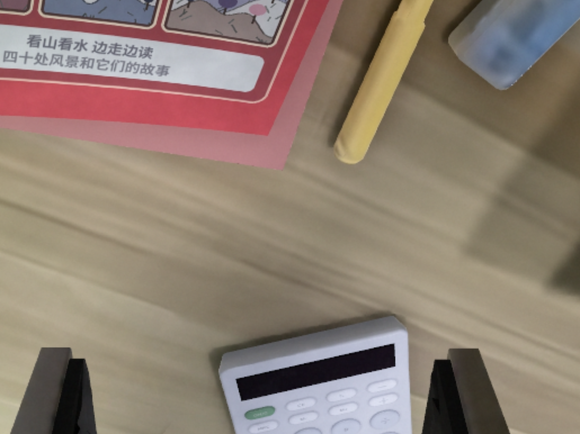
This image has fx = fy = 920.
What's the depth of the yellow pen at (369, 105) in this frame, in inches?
The depth is 13.4 inches.

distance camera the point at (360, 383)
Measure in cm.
It's 44.2 centimeters away.

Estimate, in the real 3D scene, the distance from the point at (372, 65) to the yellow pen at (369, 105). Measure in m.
It's about 0.014 meters.

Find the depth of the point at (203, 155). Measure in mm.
Around 348 millimeters.

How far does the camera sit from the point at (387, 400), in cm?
Roughly 45.3 centimeters.

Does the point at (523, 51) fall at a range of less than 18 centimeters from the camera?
no

